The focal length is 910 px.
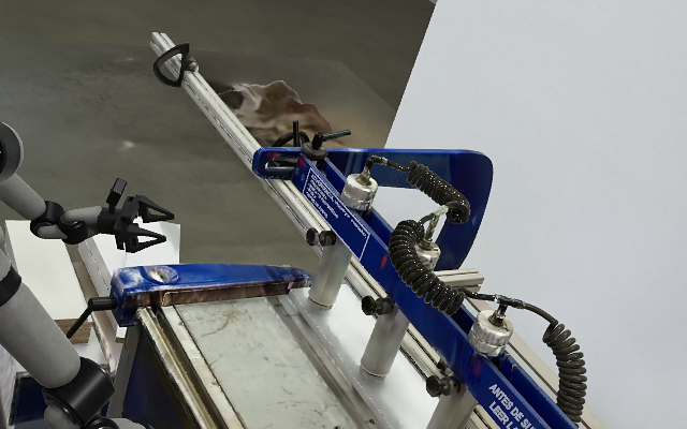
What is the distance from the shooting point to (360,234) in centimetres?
154.6

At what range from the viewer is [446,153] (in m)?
1.900

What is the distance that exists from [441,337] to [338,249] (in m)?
0.312

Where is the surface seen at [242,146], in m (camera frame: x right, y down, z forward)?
(-0.240, -0.161, 2.152)

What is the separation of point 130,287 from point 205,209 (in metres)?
2.065

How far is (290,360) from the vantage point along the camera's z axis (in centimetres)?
157.9

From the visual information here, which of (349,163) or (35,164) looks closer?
(349,163)

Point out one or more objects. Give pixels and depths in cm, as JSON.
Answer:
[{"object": "blue metal bar", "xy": [212, 285], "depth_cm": 163.7}, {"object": "silver clamp cylinder", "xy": [385, 330], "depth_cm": 150.1}]

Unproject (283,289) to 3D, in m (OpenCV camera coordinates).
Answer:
(-0.114, 0.142, 1.733)

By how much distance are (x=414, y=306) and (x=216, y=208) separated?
90.75 inches

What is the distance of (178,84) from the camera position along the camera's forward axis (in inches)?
94.95

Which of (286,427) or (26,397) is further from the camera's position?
(26,397)

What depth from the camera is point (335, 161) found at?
1.755 meters

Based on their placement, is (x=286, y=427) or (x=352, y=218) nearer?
(x=286, y=427)

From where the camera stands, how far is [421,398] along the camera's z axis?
1572mm

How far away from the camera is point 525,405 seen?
1239 mm

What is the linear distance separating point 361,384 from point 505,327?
1.120 feet

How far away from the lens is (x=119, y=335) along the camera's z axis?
2.001 metres
